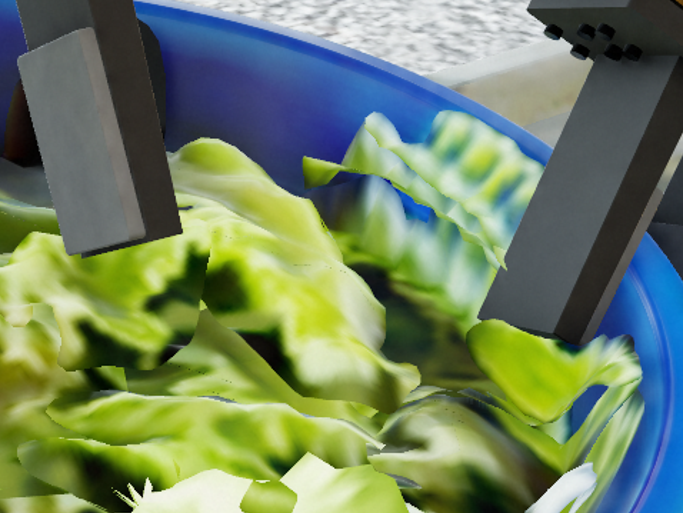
Estimate, in the real 3D scene, the distance from the spot at (310, 153) to the spot at (207, 355). Use a full sentence. As the crow flies, the spot at (310, 153) to the spot at (207, 355) is 8.2 cm.
What's the camera depth reading for the spot at (319, 103)? Use a full sentence. The scene depth at the spot at (319, 103) is 52.9 cm.
How much distance lies between the spot at (343, 396) and the spot at (513, 407), point to point? Use a full sentence. The spot at (343, 396) and the spot at (513, 407) are 4.4 cm apart.
The spot at (319, 103) to the spot at (237, 359), how far? Use a full sentence. The distance of the spot at (319, 103) from the spot at (237, 359) is about 8.6 cm.
